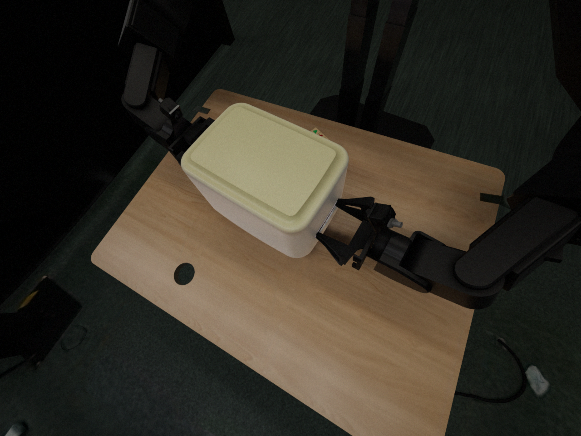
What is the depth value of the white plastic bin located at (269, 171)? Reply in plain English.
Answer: 0.328 meters from the camera.
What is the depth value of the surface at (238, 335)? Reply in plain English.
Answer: 0.435 meters from the camera.
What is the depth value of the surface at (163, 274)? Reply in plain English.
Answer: 0.497 meters from the camera.
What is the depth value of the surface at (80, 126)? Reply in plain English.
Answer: 1.148 meters from the camera.
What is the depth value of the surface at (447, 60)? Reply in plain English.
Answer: 1.470 meters from the camera.
